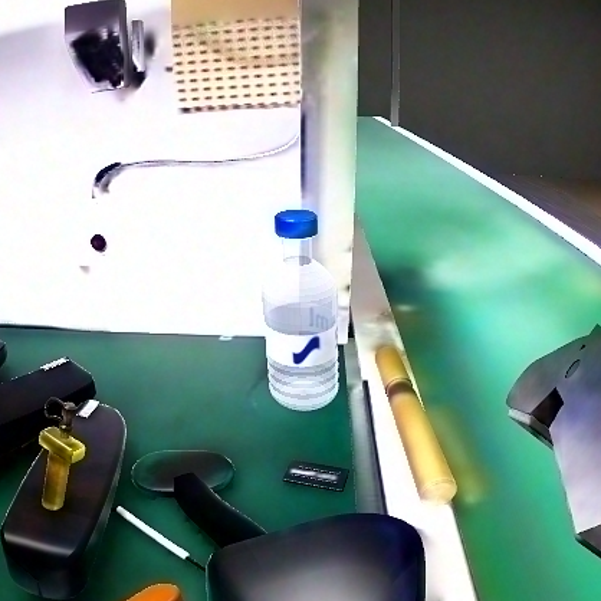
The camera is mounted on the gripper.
Could a parallel gripper set to 10 centimeters close around the clear water bottle at (314,296)? True or false?
True
Guess how far the clear water bottle at (314,296) is from the lens. Roughly is fine.
~42 centimeters
